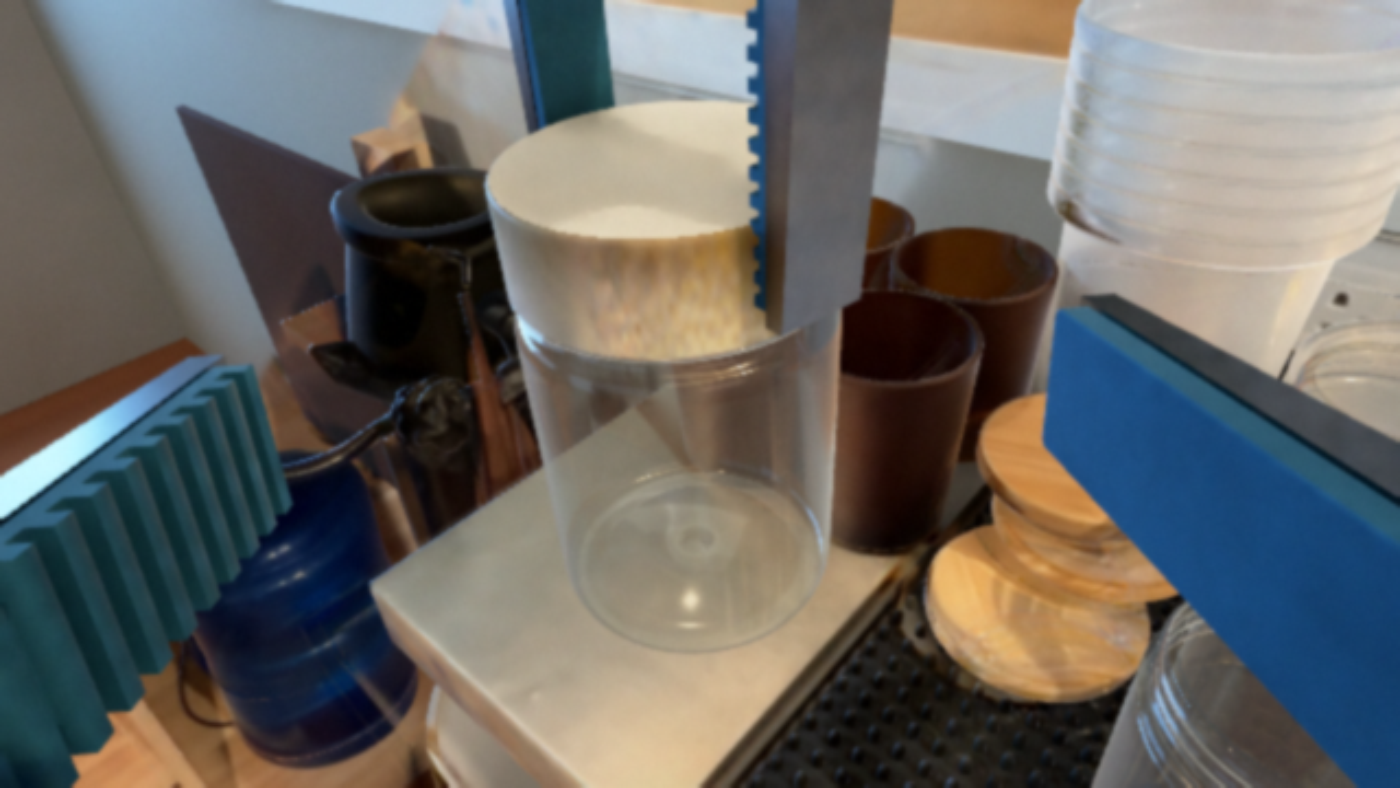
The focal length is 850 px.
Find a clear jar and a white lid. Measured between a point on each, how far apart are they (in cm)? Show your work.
Clear jar: at (736, 495), depth ~ 15.2 cm
White lid: at (604, 233), depth ~ 12.3 cm
Offset in the image plane ~ 4.6 cm
Depth offset = 15.2 - 12.3 = 2.9 cm
Straight-line distance = sqrt(offset in the image plane**2 + depth offset**2) = sqrt(4.6**2 + 2.9**2) = 5.4 cm
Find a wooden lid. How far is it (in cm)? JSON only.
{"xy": [961, 598], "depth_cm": 29.6}
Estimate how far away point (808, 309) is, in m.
0.128
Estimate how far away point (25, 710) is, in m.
0.053
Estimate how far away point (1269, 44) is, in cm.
35.3
